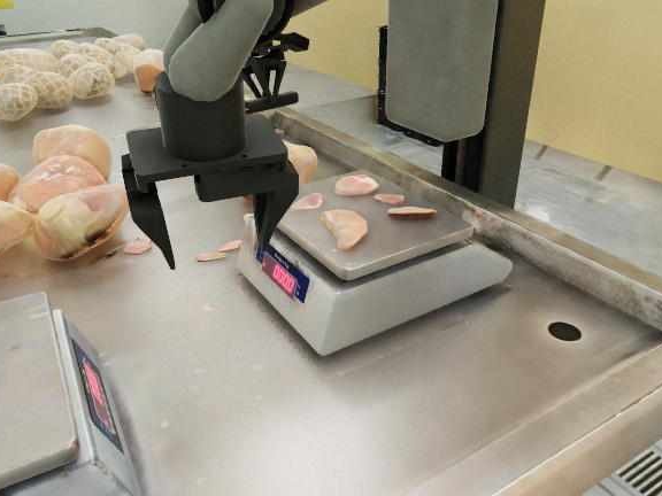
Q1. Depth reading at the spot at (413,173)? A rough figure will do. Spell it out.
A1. thirty-eight inches

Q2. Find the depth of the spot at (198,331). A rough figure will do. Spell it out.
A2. twenty-six inches

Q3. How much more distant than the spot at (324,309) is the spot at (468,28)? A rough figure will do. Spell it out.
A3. nine inches

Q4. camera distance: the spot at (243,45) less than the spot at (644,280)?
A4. yes

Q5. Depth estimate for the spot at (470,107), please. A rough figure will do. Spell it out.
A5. thirty-five inches

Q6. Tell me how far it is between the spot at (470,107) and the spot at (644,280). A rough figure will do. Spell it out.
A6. fourteen inches

